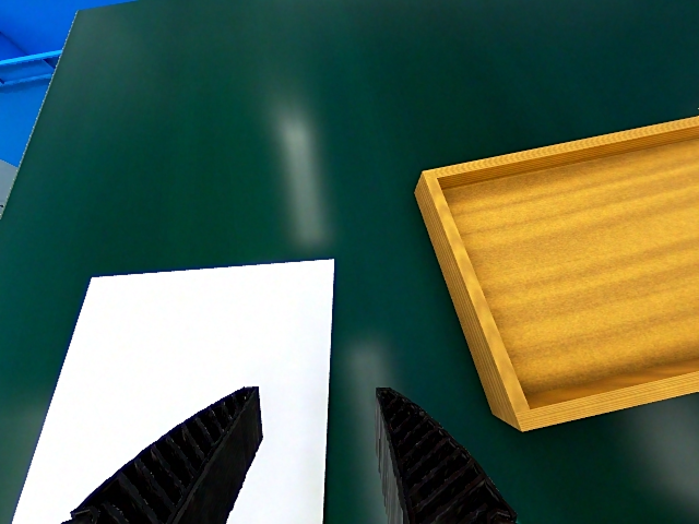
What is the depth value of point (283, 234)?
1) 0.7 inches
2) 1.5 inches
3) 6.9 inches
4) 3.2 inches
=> 3)
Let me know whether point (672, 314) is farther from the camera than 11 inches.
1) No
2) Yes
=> 1)
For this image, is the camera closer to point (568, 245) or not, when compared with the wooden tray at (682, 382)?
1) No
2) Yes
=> 1)
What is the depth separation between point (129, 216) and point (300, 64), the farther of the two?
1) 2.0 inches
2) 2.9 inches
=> 1)
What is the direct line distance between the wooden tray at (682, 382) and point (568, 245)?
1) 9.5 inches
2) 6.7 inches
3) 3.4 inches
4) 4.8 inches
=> 3)
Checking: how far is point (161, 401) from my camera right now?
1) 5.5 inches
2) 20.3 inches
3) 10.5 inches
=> 1)
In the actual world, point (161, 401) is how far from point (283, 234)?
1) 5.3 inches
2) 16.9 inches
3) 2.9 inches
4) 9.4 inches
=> 1)
